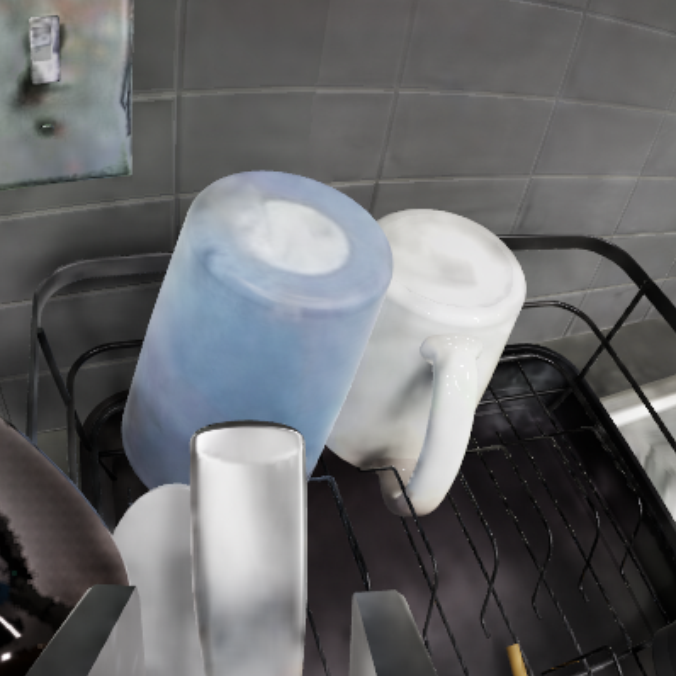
Of the black dish rack at (x=653, y=292) and the steel table knife at (x=247, y=552), nearest the camera position is the steel table knife.
Between the surface at (x=649, y=191) and the surface at (x=439, y=175), the one lying at greater depth is the surface at (x=649, y=191).
The depth at the surface at (x=223, y=384) is 200 mm.
The camera sees the surface at (x=607, y=298) at a depth of 458 mm.
The surface at (x=498, y=456) and the surface at (x=157, y=345) differ in depth, and the closer of them is the surface at (x=157, y=345).
The direct distance between the surface at (x=223, y=384) and the black dish rack at (x=653, y=292) works out to 241 mm.
Measured from the camera, the surface at (x=306, y=102) is 256 mm away.
